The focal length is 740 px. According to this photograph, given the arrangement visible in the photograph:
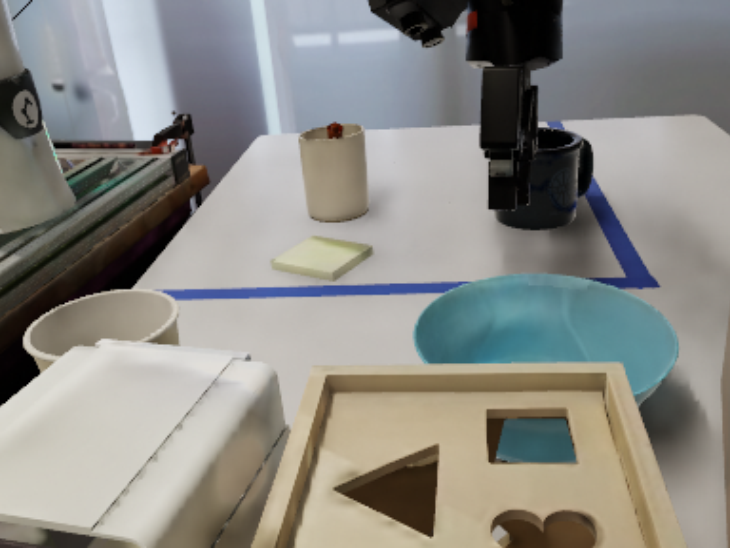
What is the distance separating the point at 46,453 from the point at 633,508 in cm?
22.6

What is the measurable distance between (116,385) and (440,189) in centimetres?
68.9

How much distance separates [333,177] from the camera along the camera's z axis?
868 millimetres

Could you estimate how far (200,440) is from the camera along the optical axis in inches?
11.94

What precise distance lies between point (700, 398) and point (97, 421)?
1.348 feet

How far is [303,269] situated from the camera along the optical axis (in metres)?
0.762

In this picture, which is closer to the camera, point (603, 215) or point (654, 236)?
point (654, 236)

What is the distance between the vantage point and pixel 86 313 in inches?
18.75

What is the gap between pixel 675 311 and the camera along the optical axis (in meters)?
0.638

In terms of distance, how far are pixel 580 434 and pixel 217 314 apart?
468 mm

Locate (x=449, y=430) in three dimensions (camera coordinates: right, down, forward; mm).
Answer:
(35, 65, 304)

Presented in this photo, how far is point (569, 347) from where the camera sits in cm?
56.4

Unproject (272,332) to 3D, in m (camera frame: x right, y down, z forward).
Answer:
(-0.082, 0.052, 0.664)

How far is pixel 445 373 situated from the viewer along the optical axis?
12.81 inches

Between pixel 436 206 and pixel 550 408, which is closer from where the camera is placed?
pixel 550 408

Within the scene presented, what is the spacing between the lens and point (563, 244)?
785 mm

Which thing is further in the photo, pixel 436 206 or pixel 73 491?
pixel 436 206

